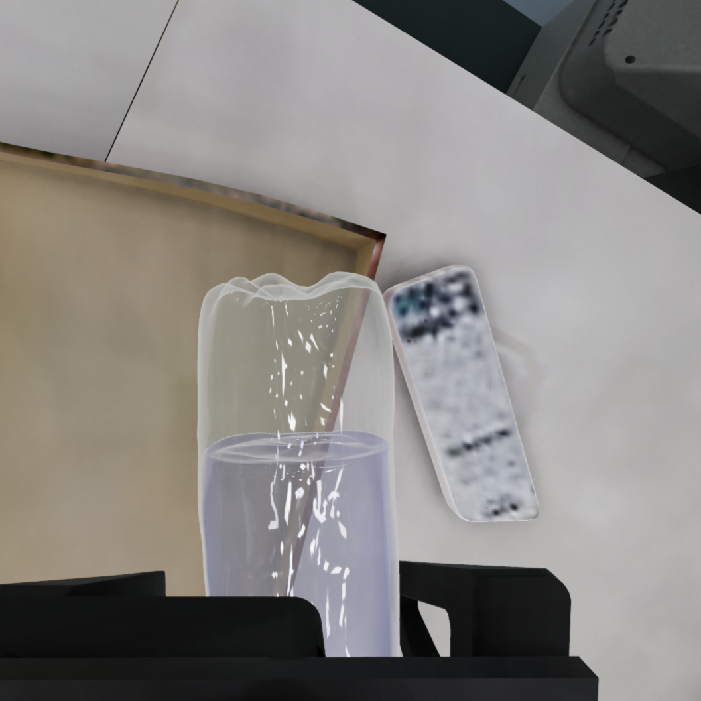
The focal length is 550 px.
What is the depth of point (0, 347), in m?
0.288
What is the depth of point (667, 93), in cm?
68.0
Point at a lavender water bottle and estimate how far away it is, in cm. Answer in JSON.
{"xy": [306, 407], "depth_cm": 14.1}
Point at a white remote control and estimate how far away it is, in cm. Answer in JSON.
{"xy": [471, 371], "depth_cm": 28.6}
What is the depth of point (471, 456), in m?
0.294
